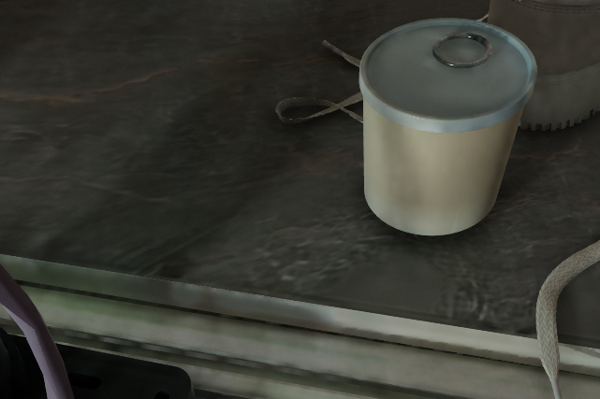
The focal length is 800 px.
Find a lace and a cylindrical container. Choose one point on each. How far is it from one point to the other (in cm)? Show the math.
Lace: pixel (545, 307), depth ≈ 34.9 cm
Cylindrical container: pixel (479, 85), depth ≈ 33.9 cm
Gap in the image plane ≈ 10.0 cm
Depth gap = 34.9 − 33.9 = 1.0 cm
Distance = √(gap in the image plane² + depth gap²) = √(10.0² + 1.0²) = 10.0 cm
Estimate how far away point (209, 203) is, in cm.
41.4
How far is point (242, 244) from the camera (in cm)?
39.3
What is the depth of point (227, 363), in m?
0.380
